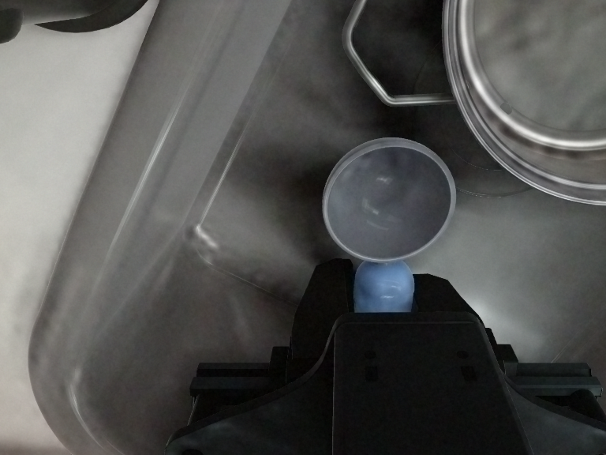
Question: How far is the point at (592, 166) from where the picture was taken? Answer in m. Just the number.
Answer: 0.160

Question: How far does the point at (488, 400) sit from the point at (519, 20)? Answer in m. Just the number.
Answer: 0.117

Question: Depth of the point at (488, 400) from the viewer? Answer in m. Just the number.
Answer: 0.083

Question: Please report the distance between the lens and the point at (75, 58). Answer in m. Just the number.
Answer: 0.108

